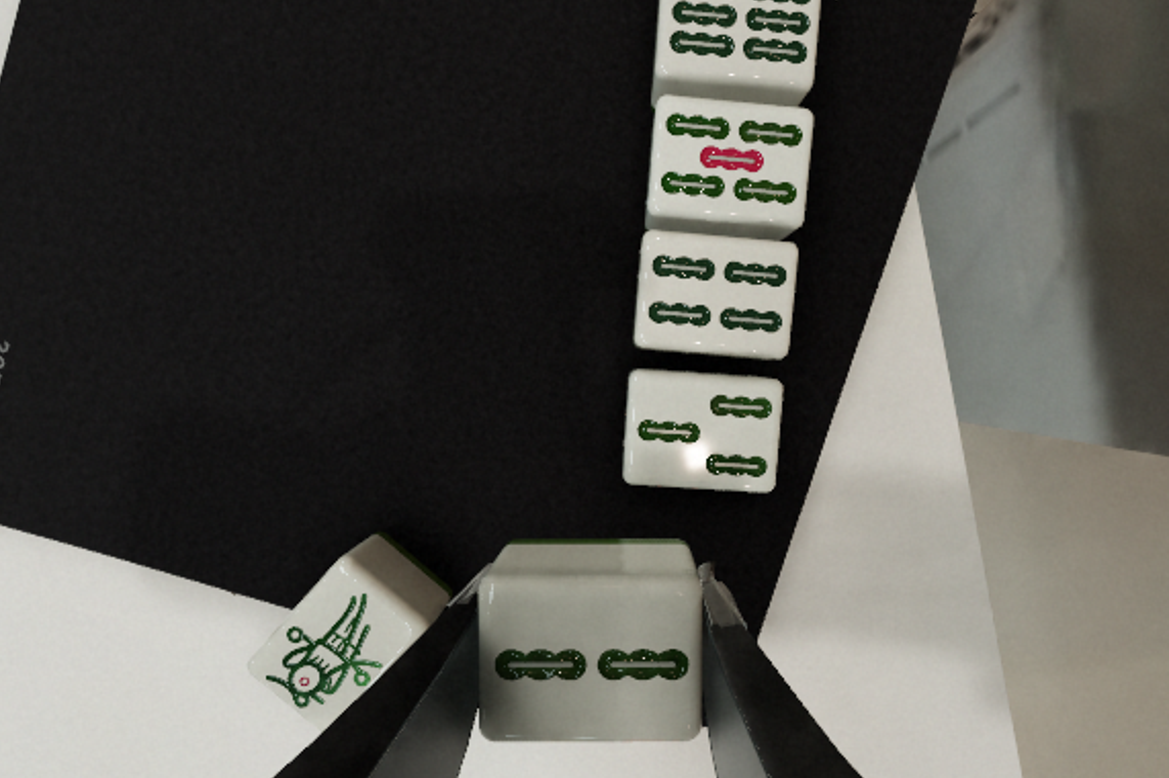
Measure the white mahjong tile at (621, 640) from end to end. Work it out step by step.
Physical size ≈ 4.3 cm
Edge pixels: (479, 640), (702, 640)
Size in pixels = 702 − 479 = 223 px
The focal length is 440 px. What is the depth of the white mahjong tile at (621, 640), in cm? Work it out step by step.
Depth = focal length × physical size ÷ size in pixels = 440 × 4.3 ÷ 223 = 8.5 cm
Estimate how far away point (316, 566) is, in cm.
14.6
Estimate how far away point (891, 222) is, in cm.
14.4
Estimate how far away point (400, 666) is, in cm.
7.5
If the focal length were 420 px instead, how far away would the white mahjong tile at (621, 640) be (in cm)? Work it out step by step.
Depth = focal length × physical size ÷ size in pixels = 420 × 4.3 ÷ 223 = 8.1 cm
